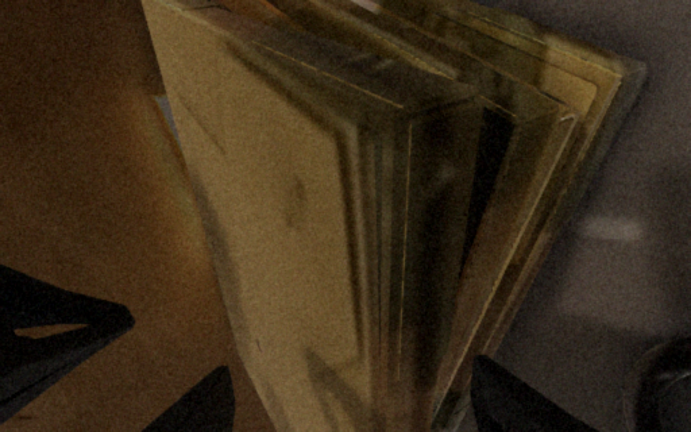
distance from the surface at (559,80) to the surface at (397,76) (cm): 7.3
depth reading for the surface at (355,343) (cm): 9.0
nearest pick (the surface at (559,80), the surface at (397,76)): surface at (397,76)
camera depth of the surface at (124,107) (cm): 30.9
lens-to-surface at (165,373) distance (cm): 39.5
